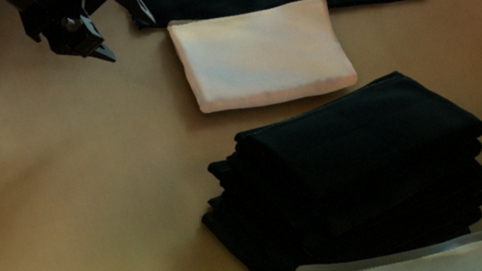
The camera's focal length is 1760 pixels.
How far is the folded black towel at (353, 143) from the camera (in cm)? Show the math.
Actual span ≈ 16.8 cm
Edges: (276, 174), (454, 103)
Span in the image = √((454 - 276)² + (174 - 103)²) = 192 px
Distance from the camera = focal length · actual span / span in the image = 1760 · 16.8 / 192 = 154.0 cm
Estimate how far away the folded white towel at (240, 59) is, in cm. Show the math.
Actual span ≈ 16.0 cm
Edges: (184, 69), (338, 42)
Span in the image = √((338 - 184)² + (69 - 42)²) = 156 px
Distance from the camera = focal length · actual span / span in the image = 1760 · 16.0 / 156 = 180.5 cm
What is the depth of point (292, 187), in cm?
144.2
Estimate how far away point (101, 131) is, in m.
1.65
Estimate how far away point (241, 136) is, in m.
1.51
